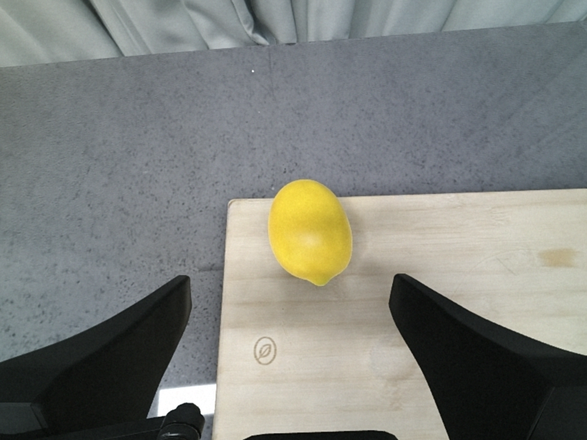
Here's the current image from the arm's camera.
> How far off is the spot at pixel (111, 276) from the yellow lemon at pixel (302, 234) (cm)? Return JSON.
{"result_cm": 20.3}
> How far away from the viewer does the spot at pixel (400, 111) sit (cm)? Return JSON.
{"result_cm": 30.2}
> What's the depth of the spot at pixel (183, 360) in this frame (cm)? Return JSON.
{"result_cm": 21.1}
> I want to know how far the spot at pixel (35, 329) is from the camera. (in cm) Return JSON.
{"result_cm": 22.1}
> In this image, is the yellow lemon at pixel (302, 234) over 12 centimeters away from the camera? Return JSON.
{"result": true}
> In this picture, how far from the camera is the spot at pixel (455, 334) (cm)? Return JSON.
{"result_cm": 8.0}
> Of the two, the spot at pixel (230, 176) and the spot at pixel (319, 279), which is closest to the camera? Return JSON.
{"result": "spot at pixel (319, 279)"}
